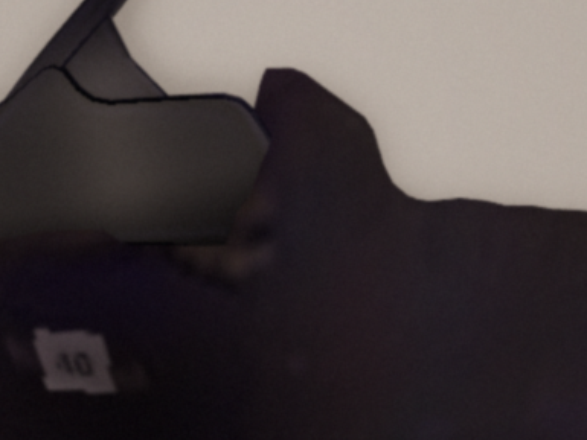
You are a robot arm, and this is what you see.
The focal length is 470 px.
(1) What's the z-distance of the black hanger at (185, 162) from the camera? [centimetres] Roughly is fine. Say it as you would aloud.
Solution: Eleven centimetres
(2) Say the depth of point (133, 433). [centimetres] Roughly is fine. Say it as you would aloud.
Solution: Thirteen centimetres
(3) Give me the range from the camera to point (410, 160). [centimetres] Roughly is fine. Say it as you would aloud.
Solution: Thirteen centimetres
(4) Less than 30 centimetres between the lens and point (529, 212)? (yes/no)
Solution: Yes
(5) What's the range from the camera to point (352, 405)? [centimetres] Roughly is fine. Say it as you would aloud.
Solution: Thirteen centimetres
(6) Tell me the distance from the viewpoint to point (506, 137). [centimetres] Roughly is fine. Say it as you would aloud.
Solution: Thirteen centimetres
(7) I'm wondering how far the black hanger at (185, 162) is from point (529, 212). [centimetres] Roughly is fine. Say it as you would aloud.
Solution: Ten centimetres
(8) camera to point (438, 165) distance pls
[centimetres] Roughly is fine. Say it as you would aloud.
Solution: Thirteen centimetres
